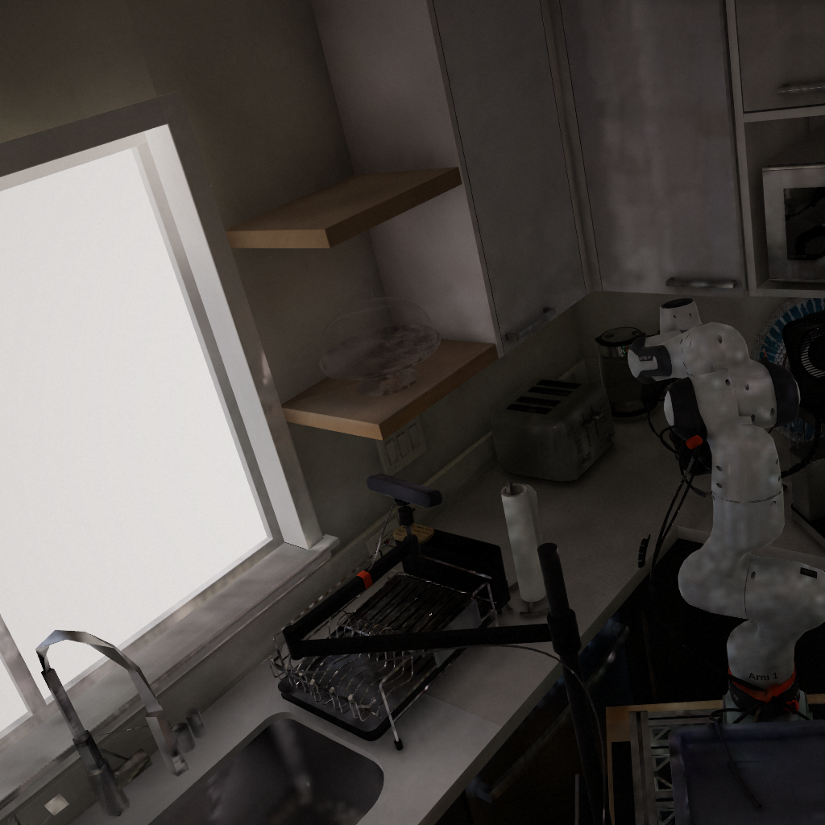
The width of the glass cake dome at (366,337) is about 0.24 m.
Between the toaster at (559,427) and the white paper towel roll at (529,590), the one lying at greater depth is the toaster.
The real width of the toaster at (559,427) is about 0.36 m.
